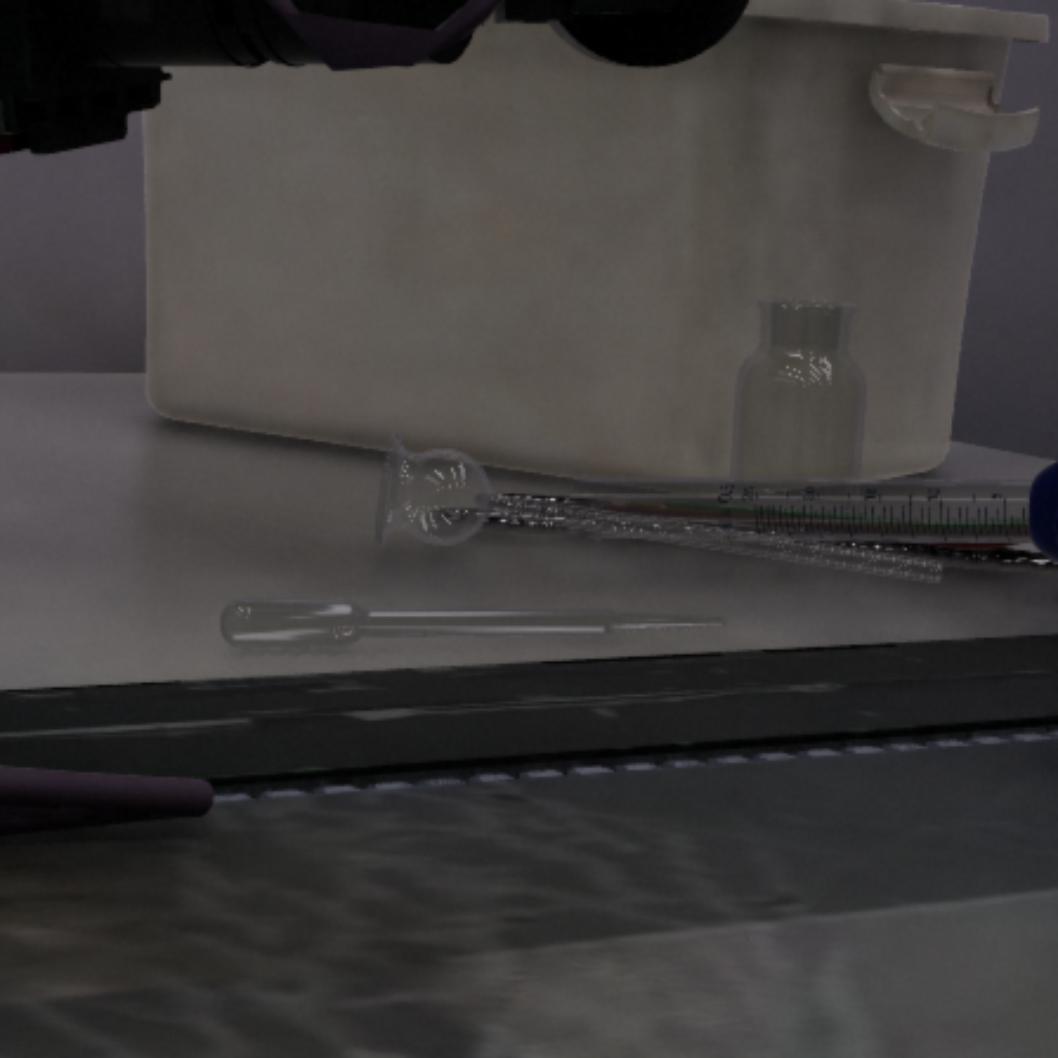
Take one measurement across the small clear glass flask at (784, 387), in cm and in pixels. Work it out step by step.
True span: about 4.4 cm
Edges: (734, 387), (866, 387)
Span in pixels = 866 - 734 = 132 px
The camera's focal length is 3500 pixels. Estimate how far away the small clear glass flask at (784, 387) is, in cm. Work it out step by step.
Distance = focal length * true span / span in pixels = 3500 * 4.4 / 132 = 116.7 cm
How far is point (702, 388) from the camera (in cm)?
124.1
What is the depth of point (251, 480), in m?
1.217
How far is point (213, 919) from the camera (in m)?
0.576
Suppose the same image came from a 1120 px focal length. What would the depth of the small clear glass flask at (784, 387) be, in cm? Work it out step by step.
Distance = focal length * true span / span in pixels = 1120 * 4.4 / 132 = 37.3 cm
